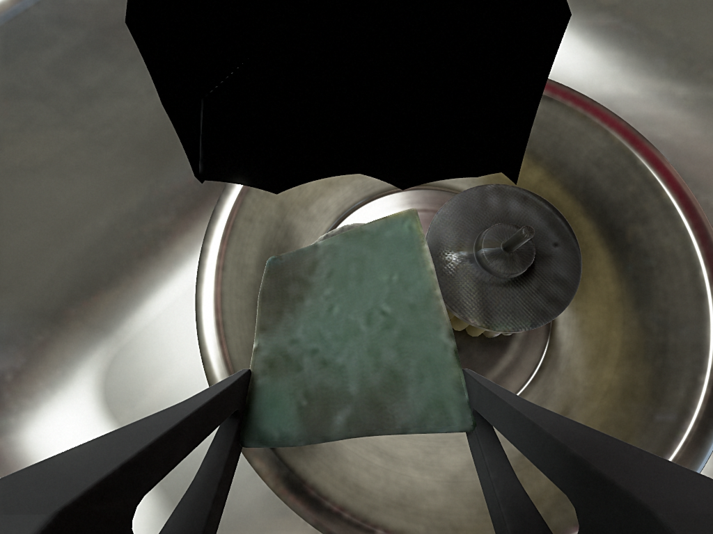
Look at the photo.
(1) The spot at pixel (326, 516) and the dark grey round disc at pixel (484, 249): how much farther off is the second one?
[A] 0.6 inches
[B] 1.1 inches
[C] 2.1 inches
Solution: [C] 2.1 inches
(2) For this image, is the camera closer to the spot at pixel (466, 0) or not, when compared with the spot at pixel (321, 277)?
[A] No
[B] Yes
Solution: [B] Yes
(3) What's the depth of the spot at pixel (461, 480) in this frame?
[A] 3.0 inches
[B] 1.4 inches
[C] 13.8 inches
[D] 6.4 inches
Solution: [D] 6.4 inches
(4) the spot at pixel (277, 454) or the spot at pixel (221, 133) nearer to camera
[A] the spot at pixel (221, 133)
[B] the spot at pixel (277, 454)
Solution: [A] the spot at pixel (221, 133)
